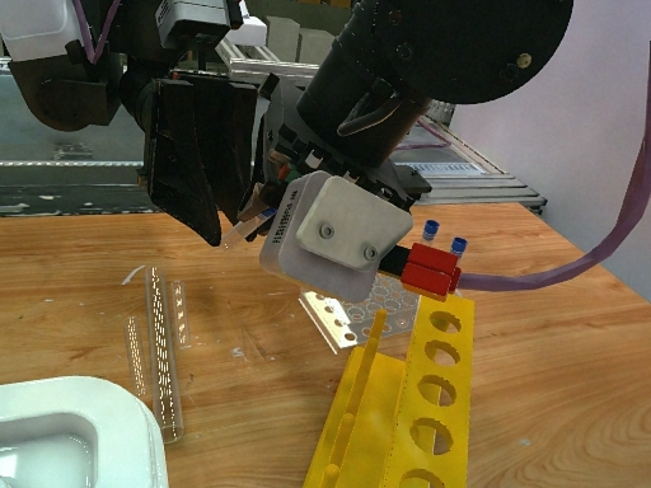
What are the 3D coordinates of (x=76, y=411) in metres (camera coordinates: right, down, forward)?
(-0.079, 0.053, 0.155)

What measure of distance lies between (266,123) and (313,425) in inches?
8.40

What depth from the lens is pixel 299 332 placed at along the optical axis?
429mm

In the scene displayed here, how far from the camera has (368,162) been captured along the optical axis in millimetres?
248

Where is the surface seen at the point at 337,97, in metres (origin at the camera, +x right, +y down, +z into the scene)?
(0.006, -0.070, 0.231)

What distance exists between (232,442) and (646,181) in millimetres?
284

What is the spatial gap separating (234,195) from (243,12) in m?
0.864

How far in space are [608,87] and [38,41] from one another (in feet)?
2.227

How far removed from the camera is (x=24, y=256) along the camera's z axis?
17.81 inches

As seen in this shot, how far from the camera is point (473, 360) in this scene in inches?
17.20

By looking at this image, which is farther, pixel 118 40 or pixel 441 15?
pixel 118 40

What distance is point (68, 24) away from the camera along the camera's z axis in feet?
1.288

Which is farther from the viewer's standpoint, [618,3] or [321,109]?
[618,3]

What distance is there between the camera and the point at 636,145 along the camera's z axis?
0.636 meters

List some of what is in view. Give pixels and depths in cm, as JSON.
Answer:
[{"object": "clear uncapped test tube", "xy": [179, 290], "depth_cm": 43.0}, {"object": "large clear test tube", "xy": [172, 403], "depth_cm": 32.6}, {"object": "small clear test tube", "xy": [131, 331], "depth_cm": 38.1}, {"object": "yellow test tube rack", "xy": [373, 450], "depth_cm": 32.6}]

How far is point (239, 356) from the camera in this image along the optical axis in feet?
1.294

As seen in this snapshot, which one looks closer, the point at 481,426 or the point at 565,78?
the point at 481,426

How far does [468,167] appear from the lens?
83.9 centimetres
